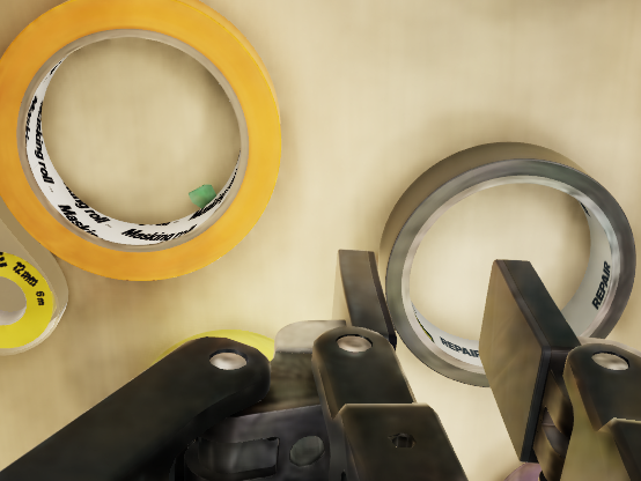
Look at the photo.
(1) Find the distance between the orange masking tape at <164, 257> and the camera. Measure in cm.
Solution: 32.1cm.
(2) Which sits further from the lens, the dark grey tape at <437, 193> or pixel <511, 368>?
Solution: The dark grey tape at <437, 193>.
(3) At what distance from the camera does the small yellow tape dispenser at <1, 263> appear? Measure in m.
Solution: 0.330m.
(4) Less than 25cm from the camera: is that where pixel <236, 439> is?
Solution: Yes.
